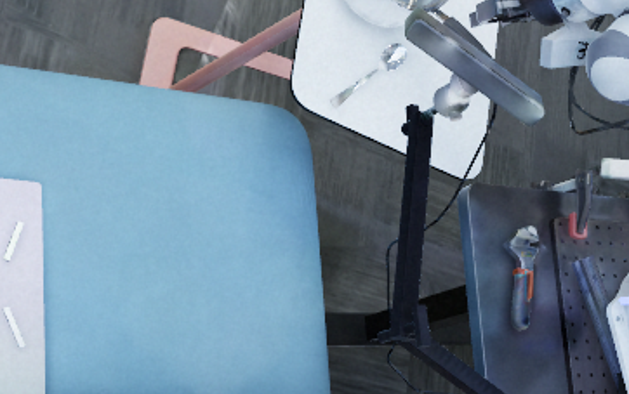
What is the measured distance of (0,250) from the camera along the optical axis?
169.4 cm

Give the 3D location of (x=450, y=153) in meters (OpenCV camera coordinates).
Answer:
(0.217, -0.069, 1.938)

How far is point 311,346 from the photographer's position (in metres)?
1.922

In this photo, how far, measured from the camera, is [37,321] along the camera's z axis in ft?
5.554

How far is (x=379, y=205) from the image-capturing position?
261.4 cm

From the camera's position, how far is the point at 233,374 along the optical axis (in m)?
1.835

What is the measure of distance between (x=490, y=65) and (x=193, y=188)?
2.423ft

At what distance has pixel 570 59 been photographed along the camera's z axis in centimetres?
164.1

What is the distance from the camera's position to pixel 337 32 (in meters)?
1.884

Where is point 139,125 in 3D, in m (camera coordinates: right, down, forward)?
(-0.259, -0.105, 1.868)

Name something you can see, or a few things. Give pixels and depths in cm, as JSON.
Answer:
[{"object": "adjustable wrench", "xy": [525, 261], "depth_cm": 176.1}]

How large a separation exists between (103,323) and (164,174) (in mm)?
252

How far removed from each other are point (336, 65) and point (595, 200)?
1.489ft

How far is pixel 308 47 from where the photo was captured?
72.73 inches
